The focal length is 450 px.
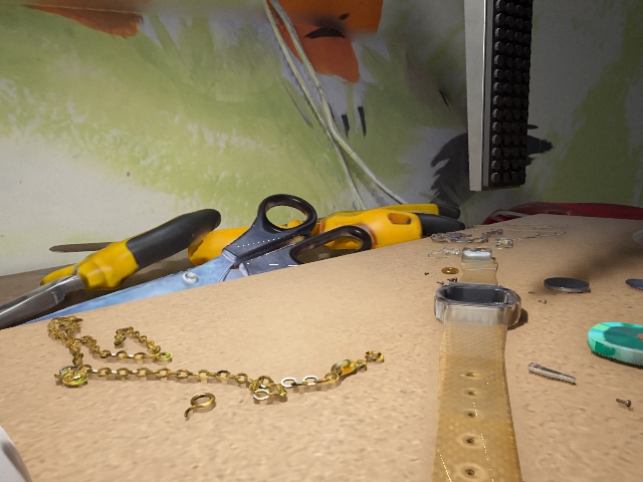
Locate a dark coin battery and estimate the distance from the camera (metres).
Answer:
(548,282), 0.182 metres

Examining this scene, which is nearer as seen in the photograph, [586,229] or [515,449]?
[515,449]

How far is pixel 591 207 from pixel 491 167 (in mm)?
536

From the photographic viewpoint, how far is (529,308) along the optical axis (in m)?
0.16

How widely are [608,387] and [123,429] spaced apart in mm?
110

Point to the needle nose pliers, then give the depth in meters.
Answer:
(158, 248), 0.255 meters

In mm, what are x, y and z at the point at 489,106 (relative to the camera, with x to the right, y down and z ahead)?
(52, -41, 137)

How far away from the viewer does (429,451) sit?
8.4cm

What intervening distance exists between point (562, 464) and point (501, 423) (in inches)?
0.47

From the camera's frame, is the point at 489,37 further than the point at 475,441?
Yes

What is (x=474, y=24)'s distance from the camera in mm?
137

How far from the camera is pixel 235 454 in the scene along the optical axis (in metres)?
0.09

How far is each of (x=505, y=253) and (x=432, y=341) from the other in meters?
0.14

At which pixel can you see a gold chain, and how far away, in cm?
[347,364], 11.4 cm

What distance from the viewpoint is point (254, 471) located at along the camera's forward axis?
8.0cm

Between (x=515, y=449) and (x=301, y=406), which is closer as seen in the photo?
(x=515, y=449)

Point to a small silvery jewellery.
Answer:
[502, 242]

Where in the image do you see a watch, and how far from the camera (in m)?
[459,454], 0.079 m

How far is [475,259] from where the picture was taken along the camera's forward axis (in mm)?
224

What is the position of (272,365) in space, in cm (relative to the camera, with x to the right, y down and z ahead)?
(-1.3, 3.4, 12.2)

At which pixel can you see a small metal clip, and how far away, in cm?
[544,372], 11.0 cm

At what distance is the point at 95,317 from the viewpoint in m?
0.17

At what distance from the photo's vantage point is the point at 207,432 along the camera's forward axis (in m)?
0.09
